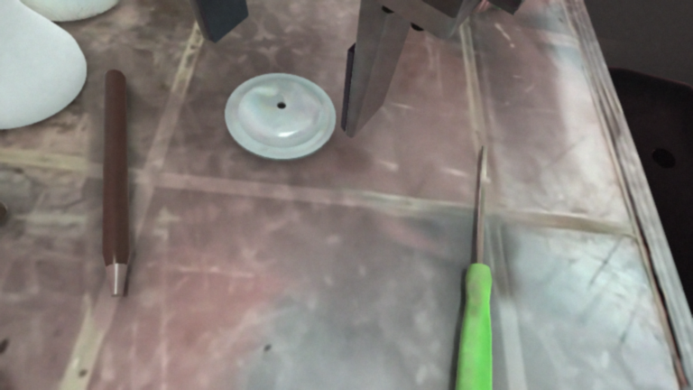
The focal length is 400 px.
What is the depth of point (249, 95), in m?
0.181
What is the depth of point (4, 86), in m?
0.152
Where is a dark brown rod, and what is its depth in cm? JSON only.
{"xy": [115, 198], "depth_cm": 14.6}
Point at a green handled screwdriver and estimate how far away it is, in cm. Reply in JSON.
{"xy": [477, 313], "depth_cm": 14.4}
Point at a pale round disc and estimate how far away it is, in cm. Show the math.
Pixel: (304, 110)
Edges: (224, 116), (335, 116)
Size in pixels = 335 - 224 = 111 px
Physical size ≈ 5.0 cm
Distance from the camera = focal length · physical size / size in pixels = 400 · 5.0 / 111 = 18.0 cm
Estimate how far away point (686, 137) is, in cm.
72.2
